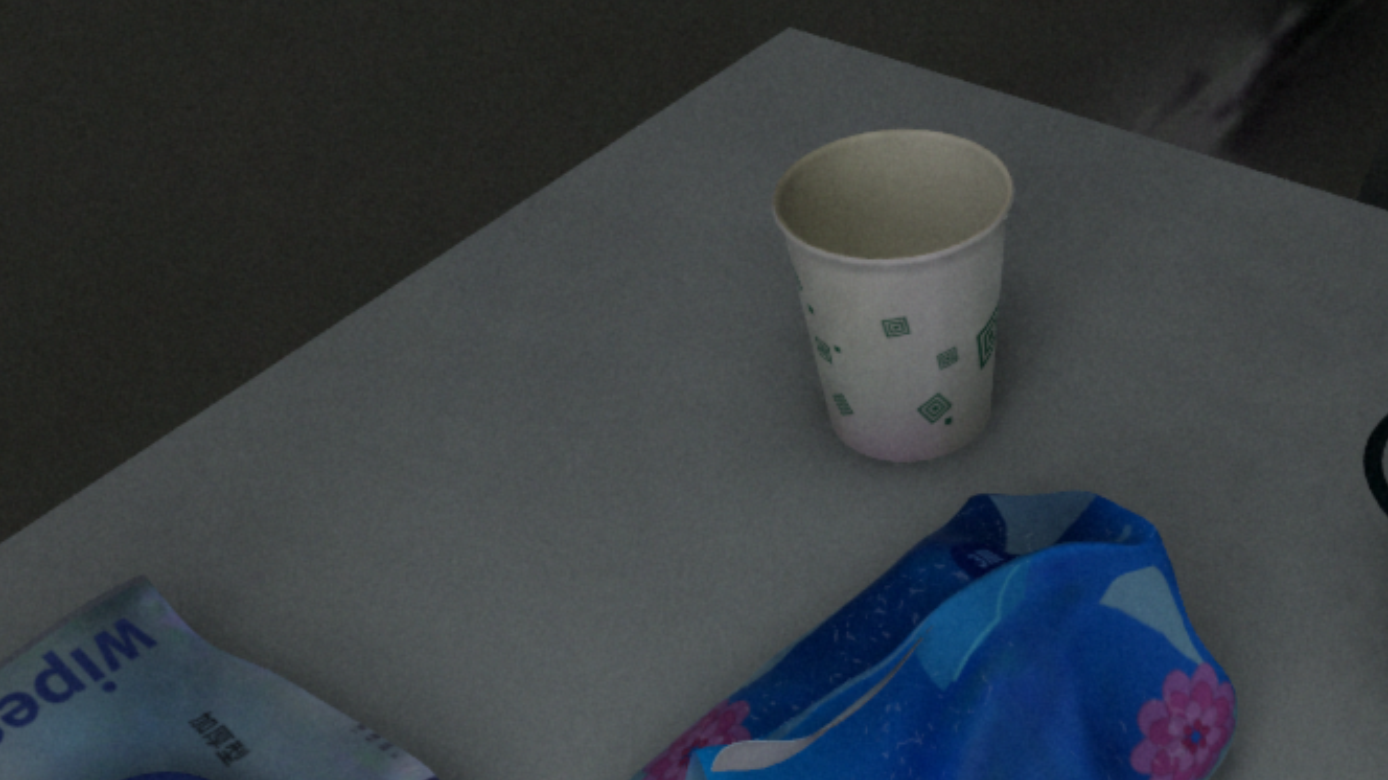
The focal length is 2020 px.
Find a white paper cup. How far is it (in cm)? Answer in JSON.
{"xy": [904, 333], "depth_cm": 59.7}
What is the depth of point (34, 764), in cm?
52.9
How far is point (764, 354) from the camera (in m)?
0.683
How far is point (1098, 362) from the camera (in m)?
0.669
